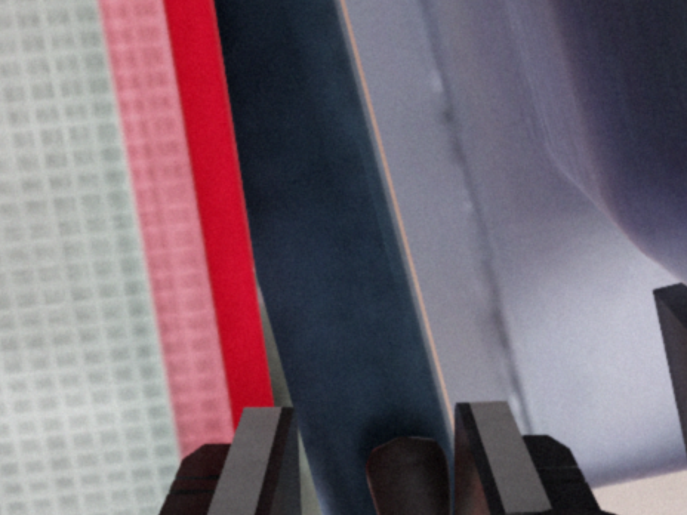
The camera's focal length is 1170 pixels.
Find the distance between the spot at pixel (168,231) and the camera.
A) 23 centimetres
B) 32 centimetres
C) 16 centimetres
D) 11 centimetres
C) 16 centimetres
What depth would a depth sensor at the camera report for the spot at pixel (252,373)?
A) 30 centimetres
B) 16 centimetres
B) 16 centimetres
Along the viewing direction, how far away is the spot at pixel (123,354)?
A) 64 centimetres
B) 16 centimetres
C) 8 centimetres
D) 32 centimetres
B) 16 centimetres
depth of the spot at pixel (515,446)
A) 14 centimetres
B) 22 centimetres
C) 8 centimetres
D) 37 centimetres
A) 14 centimetres
